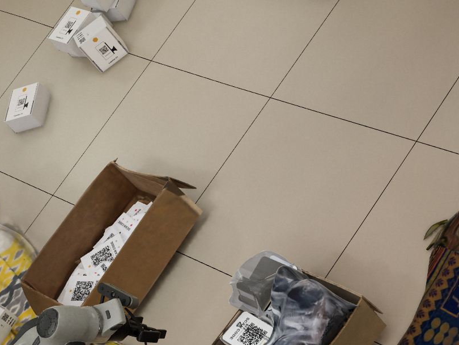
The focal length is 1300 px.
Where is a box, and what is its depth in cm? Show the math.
Location: (22, 106)
Opposite edges: (21, 131), (33, 83)
Size in pixels = sqrt((33 - 21)^2 + (131 - 83)^2) = 49 px
Actual size ≈ 17.8 cm
Depth = focal length * actual size / size in pixels = 1300 * 17.8 / 49 = 472.2 cm
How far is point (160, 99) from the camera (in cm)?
436.8
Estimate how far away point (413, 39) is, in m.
3.90
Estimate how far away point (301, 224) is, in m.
3.73
